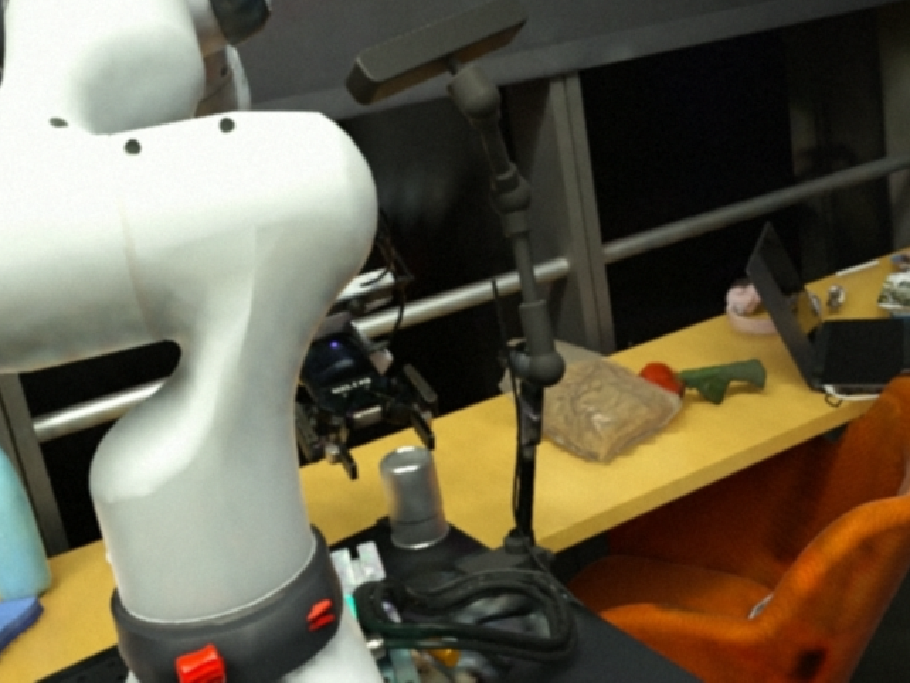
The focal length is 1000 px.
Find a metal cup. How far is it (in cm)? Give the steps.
Position in the image: (401, 476)
Endpoints: (403, 447), (423, 548)
Size in pixels = sqrt((423 - 403)**2 + (548 - 447)**2) = 103 px
Actual size ~ 9.7 cm
Distance = focal length * actual size / size in pixels = 1000 * 9.7 / 103 = 94.2 cm
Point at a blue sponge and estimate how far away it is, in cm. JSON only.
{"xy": [6, 612], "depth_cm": 126.4}
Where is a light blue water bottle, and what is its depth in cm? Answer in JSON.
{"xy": [4, 544], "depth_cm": 129.1}
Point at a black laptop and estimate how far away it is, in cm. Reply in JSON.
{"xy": [854, 354], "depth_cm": 161.5}
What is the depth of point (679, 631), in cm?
115.2
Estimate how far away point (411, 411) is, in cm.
102.5
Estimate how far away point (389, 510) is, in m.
0.963
